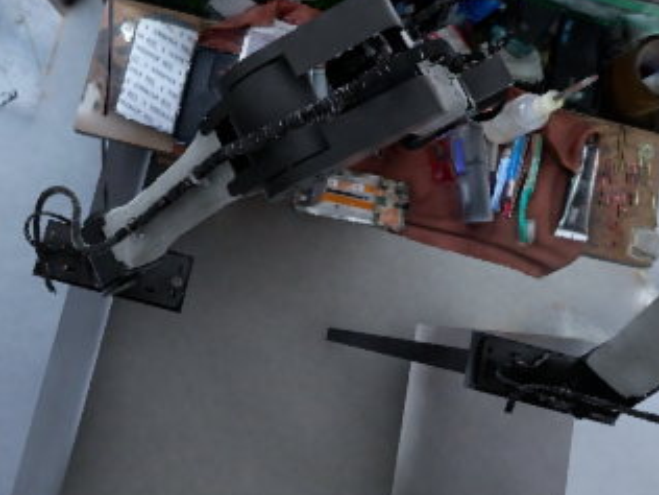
> How far apart are point (151, 193) and the opened smartphone @ (336, 193) in real space, point to point? Use a full sentence.
The real-world distance between point (151, 193) and the opened smartphone @ (336, 193) is approximately 13.5 in.
> The opened smartphone @ (336, 193) — depth? Use a full sentence.
Measured from the camera, the opened smartphone @ (336, 193) is 26.8 in away.
> How far from the camera would you say point (151, 193) is? Use a full sentence.
The depth of point (151, 193) is 15.0 in.
